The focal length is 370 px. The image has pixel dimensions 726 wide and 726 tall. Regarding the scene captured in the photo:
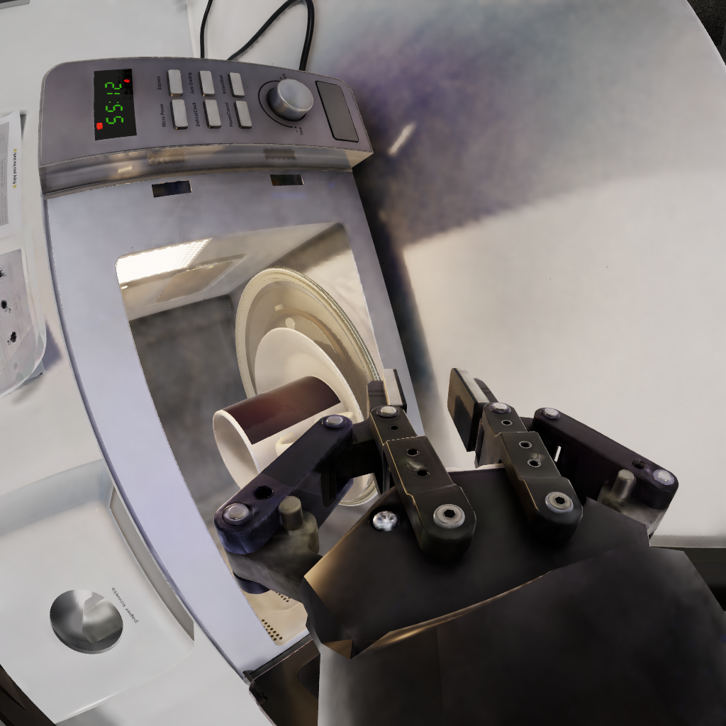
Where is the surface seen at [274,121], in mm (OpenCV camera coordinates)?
(-60, -162, 208)

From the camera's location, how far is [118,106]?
0.459ft

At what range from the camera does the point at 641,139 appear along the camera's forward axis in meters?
0.142

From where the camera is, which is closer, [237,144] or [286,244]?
[237,144]

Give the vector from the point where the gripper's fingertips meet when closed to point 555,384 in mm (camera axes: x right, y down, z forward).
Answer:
(109, 4, 68)

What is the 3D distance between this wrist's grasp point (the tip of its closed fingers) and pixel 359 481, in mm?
198

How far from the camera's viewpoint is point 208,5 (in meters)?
0.375

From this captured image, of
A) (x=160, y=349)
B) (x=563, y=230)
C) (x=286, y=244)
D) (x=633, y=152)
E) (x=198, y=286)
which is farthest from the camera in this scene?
(x=160, y=349)

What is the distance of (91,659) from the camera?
21.7cm

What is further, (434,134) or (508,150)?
(434,134)

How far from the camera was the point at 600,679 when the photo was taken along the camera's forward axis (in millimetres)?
22

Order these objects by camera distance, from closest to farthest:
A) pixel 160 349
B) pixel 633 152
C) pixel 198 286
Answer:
1. pixel 633 152
2. pixel 198 286
3. pixel 160 349

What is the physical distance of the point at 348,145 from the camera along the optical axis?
0.818 feet

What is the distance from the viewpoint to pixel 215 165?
0.678 feet

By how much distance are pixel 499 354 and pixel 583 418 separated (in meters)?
0.080

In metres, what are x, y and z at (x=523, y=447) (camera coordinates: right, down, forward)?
(0.044, 0.023, 0.094)

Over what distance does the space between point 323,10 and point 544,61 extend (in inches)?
9.75

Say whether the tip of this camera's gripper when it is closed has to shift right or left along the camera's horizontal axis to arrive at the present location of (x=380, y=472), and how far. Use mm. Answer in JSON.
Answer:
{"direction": "left", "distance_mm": 21}

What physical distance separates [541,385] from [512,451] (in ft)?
0.583

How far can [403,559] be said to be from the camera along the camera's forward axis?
2.69 inches

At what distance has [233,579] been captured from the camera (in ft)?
0.660

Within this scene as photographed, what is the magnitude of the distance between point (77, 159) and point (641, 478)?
26.9 cm

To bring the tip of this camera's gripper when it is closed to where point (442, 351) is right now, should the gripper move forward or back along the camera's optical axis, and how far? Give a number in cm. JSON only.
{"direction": "forward", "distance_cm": 13.4}

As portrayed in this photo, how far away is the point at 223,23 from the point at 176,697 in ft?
3.483

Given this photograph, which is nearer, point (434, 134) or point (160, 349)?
point (434, 134)

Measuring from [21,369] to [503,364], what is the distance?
0.509m

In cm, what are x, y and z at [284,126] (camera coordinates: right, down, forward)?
(-5.3, -16.1, 21.3)
